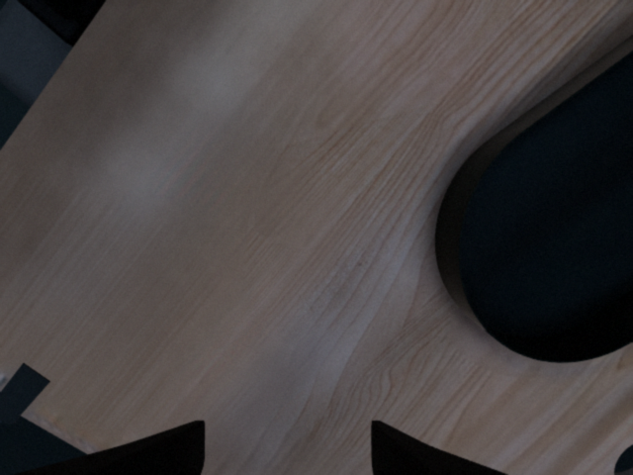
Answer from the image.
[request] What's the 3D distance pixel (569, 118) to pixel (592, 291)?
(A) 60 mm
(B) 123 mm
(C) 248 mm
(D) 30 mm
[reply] B
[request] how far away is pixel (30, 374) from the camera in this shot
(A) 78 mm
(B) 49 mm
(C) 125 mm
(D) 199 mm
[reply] D
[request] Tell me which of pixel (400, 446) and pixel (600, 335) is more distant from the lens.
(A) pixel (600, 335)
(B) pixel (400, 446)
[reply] A
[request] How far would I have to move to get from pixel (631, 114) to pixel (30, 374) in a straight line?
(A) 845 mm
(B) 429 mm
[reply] B
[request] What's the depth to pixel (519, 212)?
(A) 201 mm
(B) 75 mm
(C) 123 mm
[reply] A
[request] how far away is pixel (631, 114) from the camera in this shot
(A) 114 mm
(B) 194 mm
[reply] B
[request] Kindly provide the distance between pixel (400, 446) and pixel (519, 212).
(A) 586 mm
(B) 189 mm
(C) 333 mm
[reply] B
